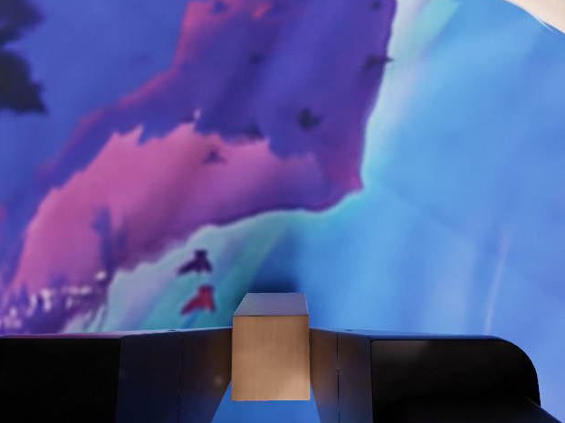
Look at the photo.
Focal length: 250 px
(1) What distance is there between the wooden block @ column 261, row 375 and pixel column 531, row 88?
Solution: 0.207 m
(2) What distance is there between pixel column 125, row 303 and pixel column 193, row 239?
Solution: 0.048 m
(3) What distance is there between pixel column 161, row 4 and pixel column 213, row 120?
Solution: 0.084 m
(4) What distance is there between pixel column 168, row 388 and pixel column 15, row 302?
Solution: 0.142 m
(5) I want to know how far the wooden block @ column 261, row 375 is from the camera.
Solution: 0.097 m
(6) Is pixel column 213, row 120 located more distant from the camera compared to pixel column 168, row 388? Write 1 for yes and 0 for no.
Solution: 1
